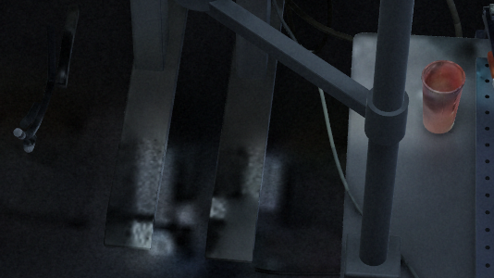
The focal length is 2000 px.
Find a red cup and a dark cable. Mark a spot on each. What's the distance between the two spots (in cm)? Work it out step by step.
Red cup: pixel (436, 97), depth ≈ 237.5 cm
Dark cable: pixel (456, 21), depth ≈ 257.6 cm
Gap across the image ≈ 10.9 cm
Depth gap = 257.6 - 237.5 = 20.1 cm
Distance = √(gap across the image² + depth gap²) = √(10.9² + 20.1²) = 22.9 cm
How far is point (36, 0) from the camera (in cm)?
351.9
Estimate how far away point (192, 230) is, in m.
3.228
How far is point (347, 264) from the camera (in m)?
2.291
